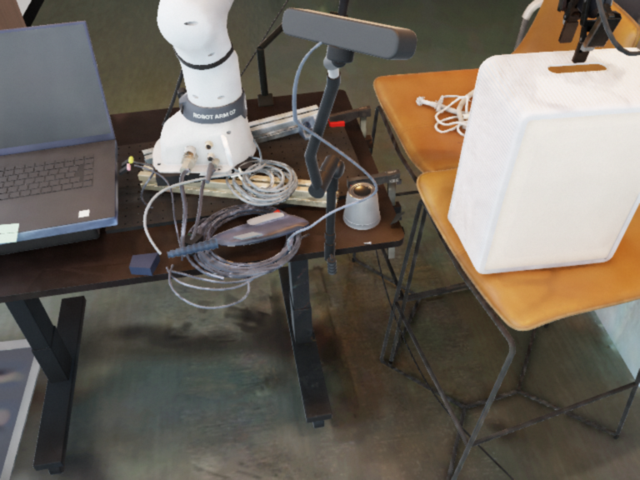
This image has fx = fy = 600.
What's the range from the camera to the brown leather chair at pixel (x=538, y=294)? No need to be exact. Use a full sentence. From where the picture was taken, the brown leather chair at pixel (x=538, y=294) is about 43 inches away.
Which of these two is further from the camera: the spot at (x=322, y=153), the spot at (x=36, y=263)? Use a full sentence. Between the spot at (x=322, y=153) and the spot at (x=36, y=263), the greater distance from the camera belongs to the spot at (x=322, y=153).
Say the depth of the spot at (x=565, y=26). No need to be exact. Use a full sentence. The distance between the lens and the spot at (x=565, y=26) is 39 inches.
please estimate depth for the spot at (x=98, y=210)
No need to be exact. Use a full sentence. The depth at the spot at (x=98, y=210) is 44 inches.
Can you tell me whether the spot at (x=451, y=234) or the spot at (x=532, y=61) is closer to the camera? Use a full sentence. Depth-wise, of the spot at (x=451, y=234) and the spot at (x=532, y=61), the nearer is the spot at (x=532, y=61).
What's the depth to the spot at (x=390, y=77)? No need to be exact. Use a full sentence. The z-distance from the camera to the spot at (x=390, y=77) is 65 inches.
